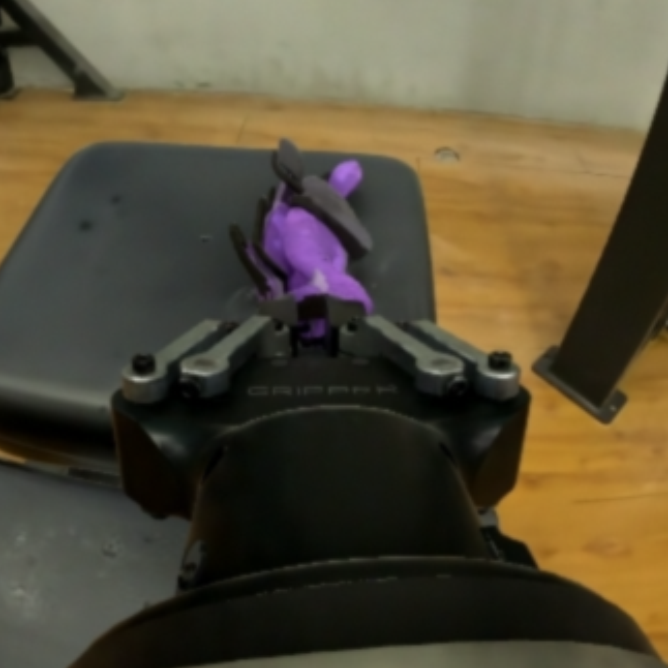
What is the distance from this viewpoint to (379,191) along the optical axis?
0.326 m

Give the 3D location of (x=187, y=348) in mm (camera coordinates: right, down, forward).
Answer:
(-34, 4, 134)

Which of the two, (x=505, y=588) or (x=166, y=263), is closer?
(x=505, y=588)

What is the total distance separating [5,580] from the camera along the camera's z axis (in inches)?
6.93

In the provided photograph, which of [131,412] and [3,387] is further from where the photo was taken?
[3,387]

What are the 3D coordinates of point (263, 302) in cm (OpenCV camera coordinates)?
(-2.4, -1.0, 19.7)

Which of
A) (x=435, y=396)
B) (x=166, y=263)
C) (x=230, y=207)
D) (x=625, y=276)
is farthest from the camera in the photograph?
(x=625, y=276)

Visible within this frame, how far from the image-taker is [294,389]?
130mm

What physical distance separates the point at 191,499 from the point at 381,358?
0.061 meters

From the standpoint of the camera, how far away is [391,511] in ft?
0.232

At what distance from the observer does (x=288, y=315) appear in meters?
0.185

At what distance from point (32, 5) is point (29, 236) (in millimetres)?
1290

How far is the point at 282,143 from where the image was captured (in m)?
0.283

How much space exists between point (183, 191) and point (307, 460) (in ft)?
0.880

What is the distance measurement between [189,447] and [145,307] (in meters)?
0.169

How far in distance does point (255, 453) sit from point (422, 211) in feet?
0.854

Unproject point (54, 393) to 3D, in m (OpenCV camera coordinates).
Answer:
(-0.119, 0.030, 0.232)

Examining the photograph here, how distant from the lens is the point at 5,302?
258 millimetres

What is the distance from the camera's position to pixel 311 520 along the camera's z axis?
0.069m

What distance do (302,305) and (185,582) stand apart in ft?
0.529

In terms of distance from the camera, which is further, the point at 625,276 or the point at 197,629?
the point at 625,276

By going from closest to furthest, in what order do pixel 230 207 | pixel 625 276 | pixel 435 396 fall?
pixel 435 396
pixel 230 207
pixel 625 276

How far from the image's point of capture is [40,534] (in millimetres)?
189
